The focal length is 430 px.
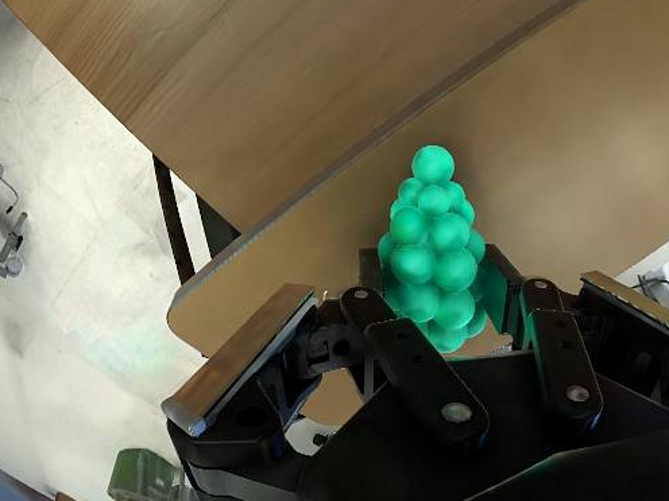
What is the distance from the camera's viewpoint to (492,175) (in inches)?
6.66

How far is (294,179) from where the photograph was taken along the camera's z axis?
31.6cm

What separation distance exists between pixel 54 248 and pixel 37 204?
6.67 inches

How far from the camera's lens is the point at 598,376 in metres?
0.083

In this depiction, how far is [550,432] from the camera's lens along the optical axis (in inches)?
2.74

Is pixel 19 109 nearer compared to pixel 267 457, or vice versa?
pixel 267 457

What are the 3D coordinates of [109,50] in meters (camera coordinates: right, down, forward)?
(-0.164, -0.141, 0.256)

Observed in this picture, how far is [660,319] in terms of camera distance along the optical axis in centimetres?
9.0

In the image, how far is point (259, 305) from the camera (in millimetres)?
214

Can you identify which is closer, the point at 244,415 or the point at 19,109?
the point at 244,415

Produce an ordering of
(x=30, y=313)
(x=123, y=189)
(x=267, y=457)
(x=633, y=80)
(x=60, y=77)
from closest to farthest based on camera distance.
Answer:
(x=267, y=457)
(x=633, y=80)
(x=60, y=77)
(x=123, y=189)
(x=30, y=313)

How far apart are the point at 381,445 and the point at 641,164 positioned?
179 millimetres

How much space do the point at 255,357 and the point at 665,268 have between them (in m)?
1.675

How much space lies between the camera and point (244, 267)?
0.200 m

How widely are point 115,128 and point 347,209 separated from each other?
3.454ft

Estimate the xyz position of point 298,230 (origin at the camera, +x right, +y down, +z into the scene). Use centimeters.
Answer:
(-1.6, -0.9, 18.7)

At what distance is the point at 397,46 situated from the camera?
0.256m

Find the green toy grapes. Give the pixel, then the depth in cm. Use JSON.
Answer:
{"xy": [422, 276], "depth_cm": 13.9}
